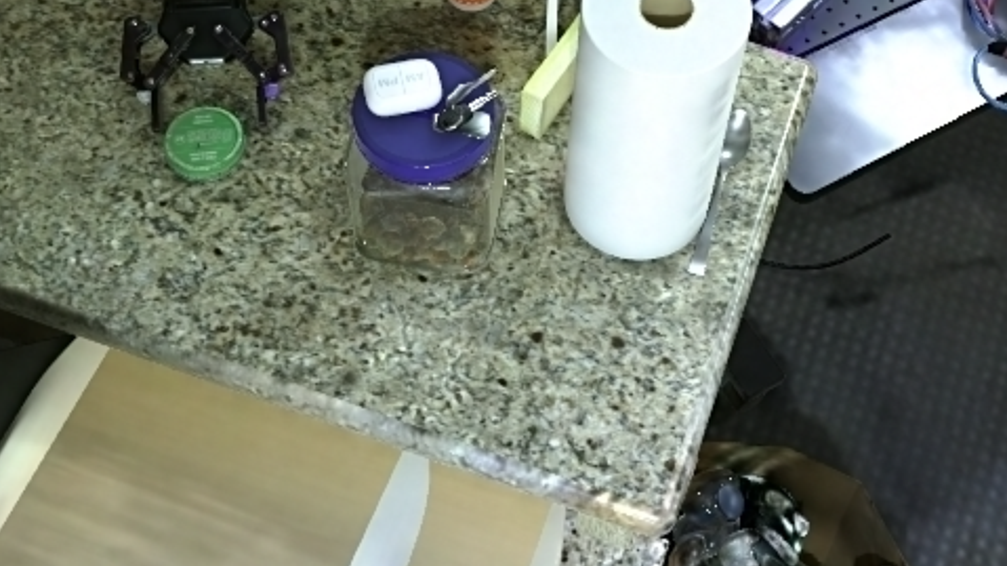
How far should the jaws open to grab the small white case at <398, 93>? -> 4.2 cm.
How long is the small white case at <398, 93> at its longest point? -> 6.0 cm.
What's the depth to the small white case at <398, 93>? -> 114.1 cm.
